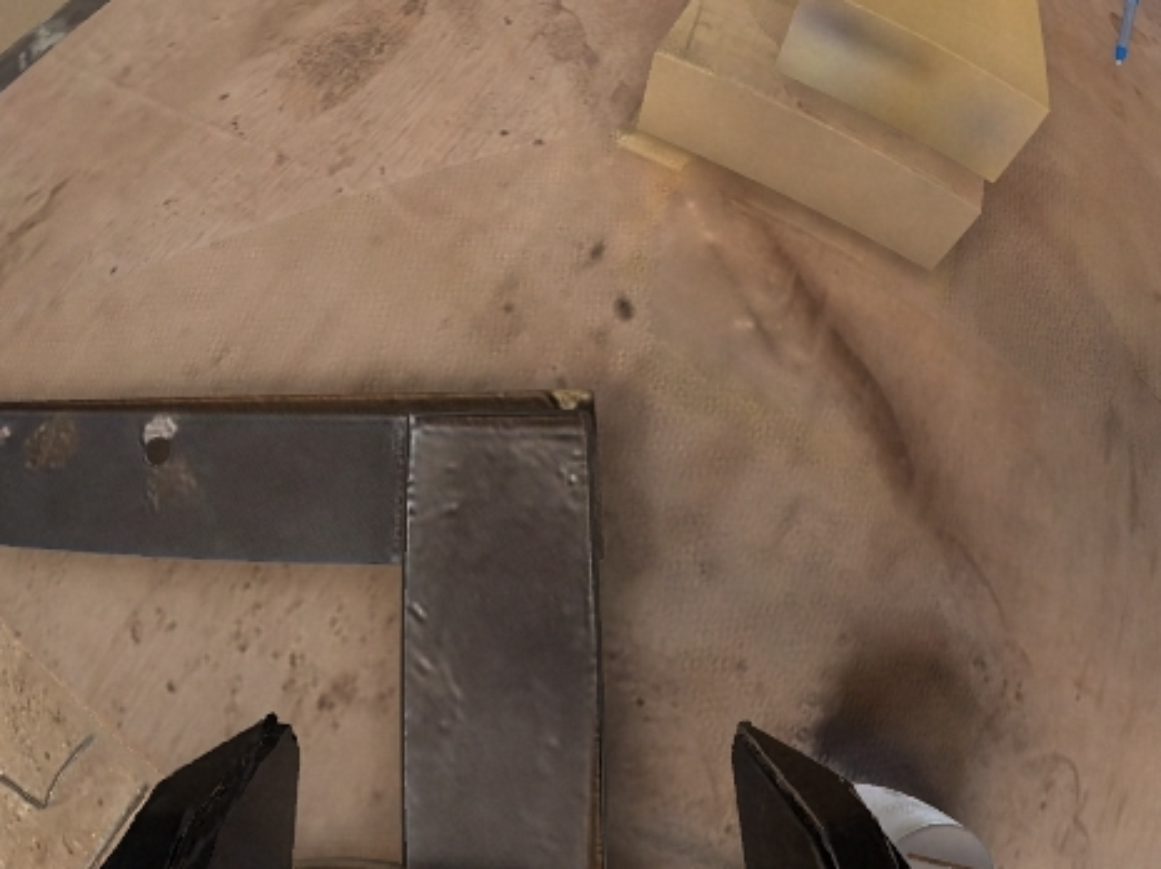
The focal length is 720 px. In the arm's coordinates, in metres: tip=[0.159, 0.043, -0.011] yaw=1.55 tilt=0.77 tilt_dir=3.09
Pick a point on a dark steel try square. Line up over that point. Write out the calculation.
Dark steel try square: at (505, 830)
Where the gripper would land: (505, 732)
Offset right in the image ≈ -0.001 m
Offset up in the image ≈ -0.018 m
Image right, in the arm's axes = (cos(yaw), sin(yaw)) = (cos(1.55), sin(1.55)) = (0.021, 1.000)
Image up, in the arm's axes = (-sin(yaw), cos(yaw)) = (-1.000, 0.021)
Move = offset right × image right + offset up × image up = -0.001 × (0.021, 1.000) + (-0.018) × (-1.000, 0.021) = (0.018, -0.001) m
Target = tip + move = (0.159, 0.043) + (0.018, -0.001) = (0.177, 0.042) m
Length of the move = √(0.018² + (-0.001)²) = 0.018 m
Lined up before moving (within 0.02 m)? 0.018 < 0.02, so yes
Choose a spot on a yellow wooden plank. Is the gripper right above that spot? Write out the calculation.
Yellow wooden plank: at (930, 3)
Where the gripper would land: (505, 732)
Offset right in the image ≈ 0.106 m
Offset up in the image ≈ 0.157 m
Image right, in the arm's axes = (cos(yaw), sin(yaw)) = (cos(1.55), sin(1.55)) = (0.021, 1.000)
Image up, in the arm's axes = (-sin(yaw), cos(yaw)) = (-1.000, 0.021)
Move = offset right × image right + offset up × image up = 0.106 × (0.021, 1.000) + 0.157 × (-1.000, 0.021) = (-0.155, 0.109) m
Target = tip + move = (0.159, 0.043) + (-0.155, 0.109) = (0.004, 0.152) m
Length of the move = √((-0.155)² + 0.109²) = 0.189 m
Lined up (within 0.02 m)? 0.189 ≥ 0.02, so no
